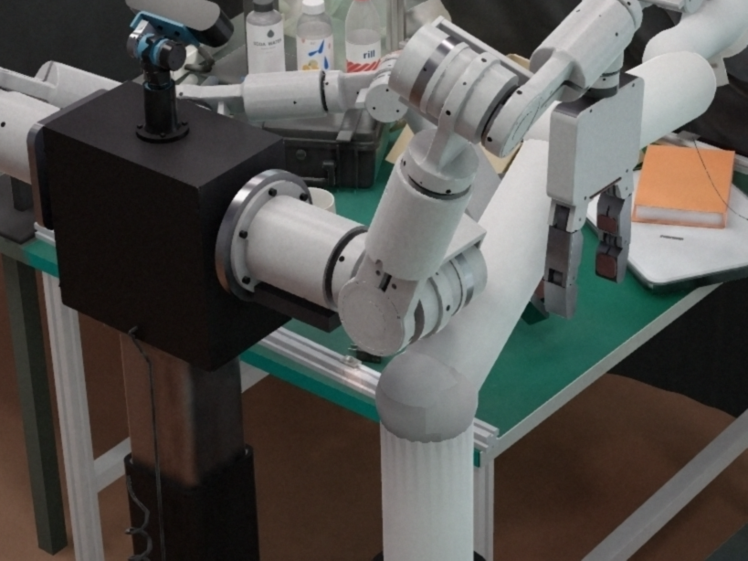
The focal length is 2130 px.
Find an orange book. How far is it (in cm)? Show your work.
Location: (674, 192)
Edge pixels: (638, 183), (730, 190)
Apparent span = √((730 - 638)² + (190 - 183)²) = 92 px
Real span ≈ 15.6 cm
Depth = focal length × real span / apparent span = 2130 × 15.6 / 92 = 361.2 cm
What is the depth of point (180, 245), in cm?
272.9
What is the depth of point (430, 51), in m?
2.299
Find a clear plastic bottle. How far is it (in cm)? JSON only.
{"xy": [368, 37], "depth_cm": 373.4}
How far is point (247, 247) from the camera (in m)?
2.688
